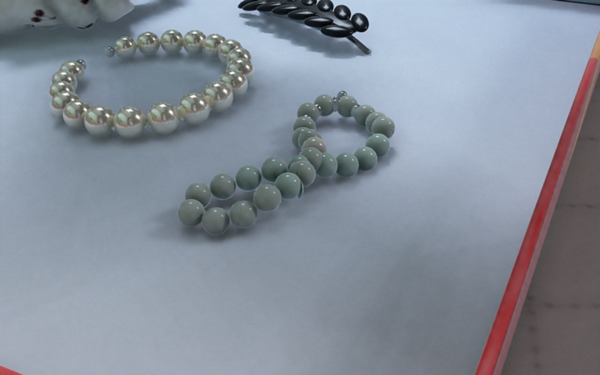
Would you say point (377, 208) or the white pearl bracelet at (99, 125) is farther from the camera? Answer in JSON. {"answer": "white pearl bracelet at (99, 125)"}
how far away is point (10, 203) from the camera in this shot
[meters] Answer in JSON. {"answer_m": 0.172}
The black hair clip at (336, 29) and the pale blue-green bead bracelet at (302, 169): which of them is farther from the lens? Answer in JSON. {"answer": "black hair clip"}
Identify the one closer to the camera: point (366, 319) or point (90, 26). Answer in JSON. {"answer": "point (366, 319)"}
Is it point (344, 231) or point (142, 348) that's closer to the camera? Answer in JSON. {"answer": "point (142, 348)"}
